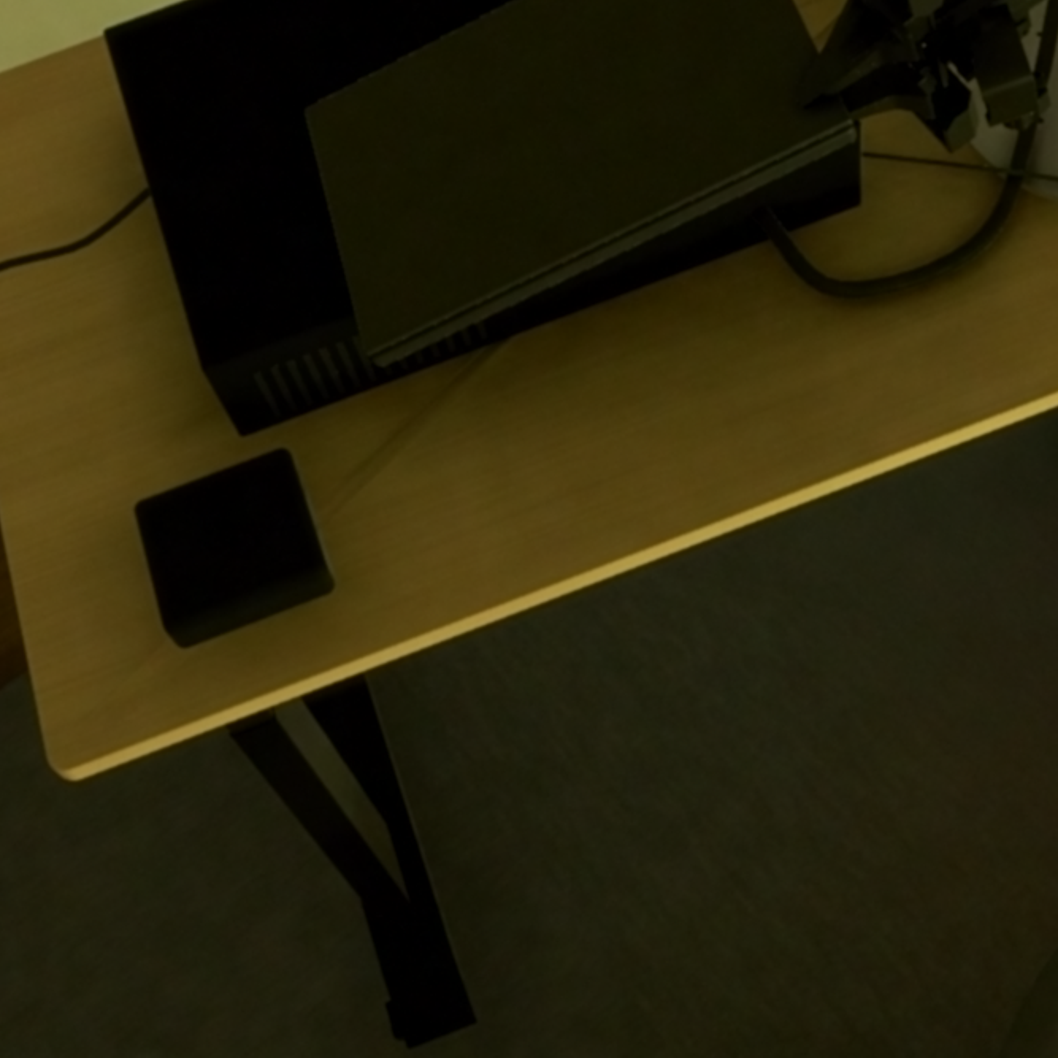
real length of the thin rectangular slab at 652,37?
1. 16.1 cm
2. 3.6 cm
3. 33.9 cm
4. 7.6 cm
3.
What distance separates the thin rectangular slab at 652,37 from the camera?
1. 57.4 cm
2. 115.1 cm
2.
